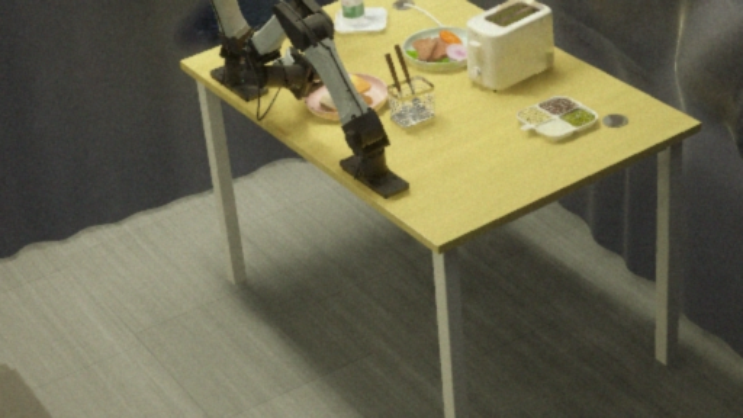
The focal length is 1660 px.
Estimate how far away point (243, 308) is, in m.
4.729
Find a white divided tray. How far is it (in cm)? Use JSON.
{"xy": [563, 109], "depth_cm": 405.6}
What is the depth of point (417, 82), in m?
4.268
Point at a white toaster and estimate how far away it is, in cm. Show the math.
Location: (524, 44)
Edges: (467, 46), (553, 46)
Size in the image = 553 - 467 = 86 px
Actual size: about 22.8 cm
Depth = focal length * actual size / size in the image = 1660 * 22.8 / 86 = 440.1 cm
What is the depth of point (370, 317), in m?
4.647
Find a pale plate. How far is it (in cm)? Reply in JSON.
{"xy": [411, 60], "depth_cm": 432.1}
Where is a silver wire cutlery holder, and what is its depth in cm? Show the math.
Location: (395, 119)
Edges: (389, 106), (433, 100)
Size in the image = sqrt((433 - 389)^2 + (106 - 100)^2) = 44 px
Actual size: about 11.4 cm
Depth = focal length * actual size / size in the image = 1660 * 11.4 / 44 = 430.1 cm
